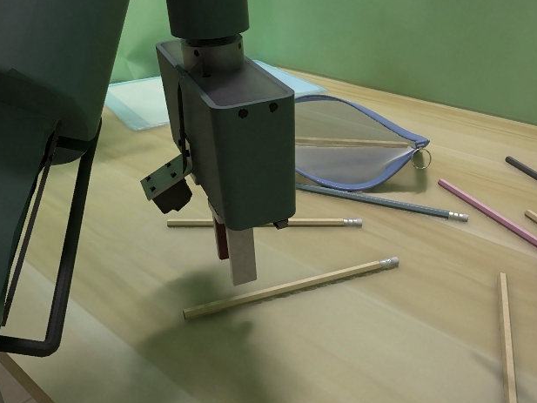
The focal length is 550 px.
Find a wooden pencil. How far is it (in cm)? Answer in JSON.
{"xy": [305, 285], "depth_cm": 44.2}
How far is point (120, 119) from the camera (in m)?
0.802
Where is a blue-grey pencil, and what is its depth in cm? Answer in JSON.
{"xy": [310, 187], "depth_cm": 59.2}
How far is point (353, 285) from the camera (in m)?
0.449
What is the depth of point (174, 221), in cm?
53.0
